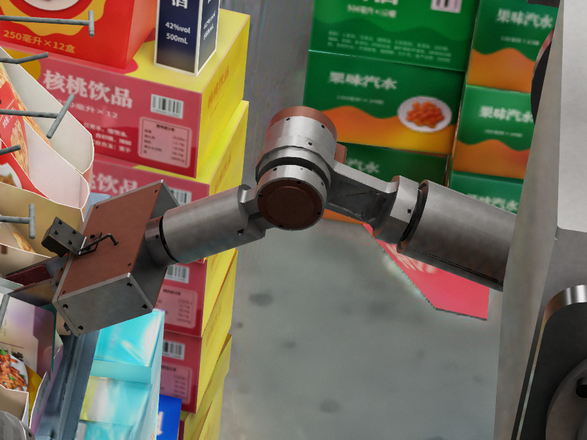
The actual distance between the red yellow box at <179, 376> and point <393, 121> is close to eighty-four centimetres.
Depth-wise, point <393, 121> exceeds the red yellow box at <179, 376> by sixty-eight centimetres.
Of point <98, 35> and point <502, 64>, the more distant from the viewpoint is point <502, 64>.
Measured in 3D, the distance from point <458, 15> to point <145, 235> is one hundred fifty-five centimetres.
